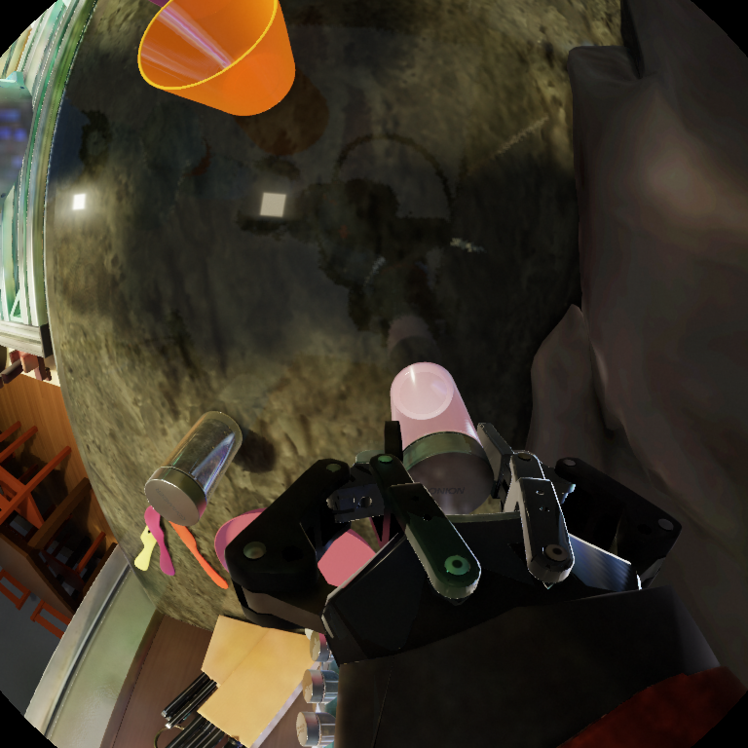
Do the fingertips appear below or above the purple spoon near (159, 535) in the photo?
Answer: In the photo, the fingertips are above the purple spoon near (159, 535).
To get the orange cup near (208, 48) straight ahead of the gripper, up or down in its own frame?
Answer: Go up.
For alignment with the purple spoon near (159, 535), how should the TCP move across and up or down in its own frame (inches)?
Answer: You'd move 11.7in left and 7.9in down.
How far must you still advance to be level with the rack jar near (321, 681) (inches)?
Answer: 0.2in or so.
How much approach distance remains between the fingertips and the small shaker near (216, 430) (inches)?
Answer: I'd say 2.5in.
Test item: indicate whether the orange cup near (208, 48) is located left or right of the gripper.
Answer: I'd say left.
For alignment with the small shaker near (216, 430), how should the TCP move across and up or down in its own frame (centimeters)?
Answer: Move the gripper 15.2cm left and 2.7cm down.
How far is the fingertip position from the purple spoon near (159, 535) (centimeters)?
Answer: Estimated at 37.5cm.
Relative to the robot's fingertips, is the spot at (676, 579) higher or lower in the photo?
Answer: In the photo, the spot at (676, 579) appears lower than the robot's fingertips.
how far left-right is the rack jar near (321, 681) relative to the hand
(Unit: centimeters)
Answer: About 8.7cm left, I think.
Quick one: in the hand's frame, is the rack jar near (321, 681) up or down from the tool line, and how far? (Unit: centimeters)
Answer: It's 30.8cm down in the gripper's frame.
